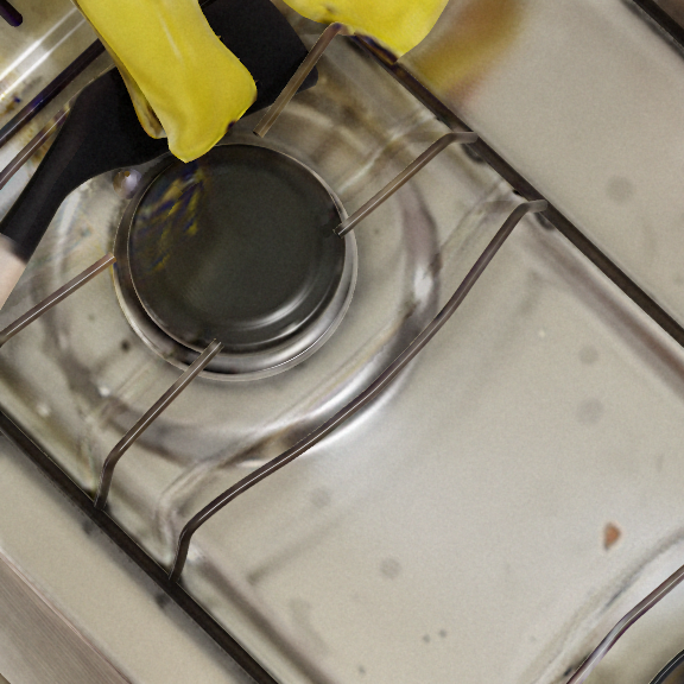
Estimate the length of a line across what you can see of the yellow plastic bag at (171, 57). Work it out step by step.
True size ≈ 3.3 cm
Edges: (125, 84), (214, 33)
Size in pixels = sqrt((214 - 125)^2 + (84 - 33)^2) = 103 px
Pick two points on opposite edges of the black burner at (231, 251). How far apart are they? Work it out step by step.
True size ≈ 7.1 cm
Edges: (127, 251), (345, 251)
Size in pixels = 345 - 127 = 218 px
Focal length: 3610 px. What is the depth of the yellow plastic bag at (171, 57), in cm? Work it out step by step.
Distance = focal length * true size / size in pixels = 3610 * 3.3 / 103 = 115.7 cm
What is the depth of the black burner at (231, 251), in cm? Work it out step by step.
Distance = focal length * true size / size in pixels = 3610 * 7.1 / 218 = 117.6 cm
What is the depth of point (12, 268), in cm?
116.4
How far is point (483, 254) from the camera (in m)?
1.158
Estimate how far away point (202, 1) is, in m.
1.174
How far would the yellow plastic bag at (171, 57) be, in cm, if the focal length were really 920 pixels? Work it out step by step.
Distance = focal length * true size / size in pixels = 920 * 3.3 / 103 = 29.5 cm
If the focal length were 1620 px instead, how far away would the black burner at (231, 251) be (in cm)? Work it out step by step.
Distance = focal length * true size / size in pixels = 1620 * 7.1 / 218 = 52.8 cm
